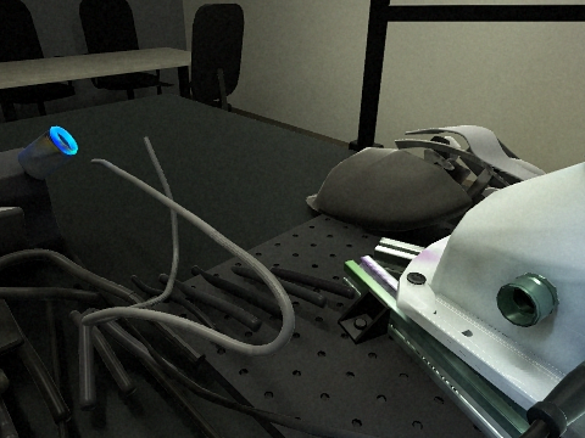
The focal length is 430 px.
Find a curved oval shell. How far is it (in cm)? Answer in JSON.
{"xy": [375, 175], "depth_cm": 43.8}
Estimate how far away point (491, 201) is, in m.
0.262
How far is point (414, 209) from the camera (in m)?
0.415
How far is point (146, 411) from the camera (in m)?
0.279
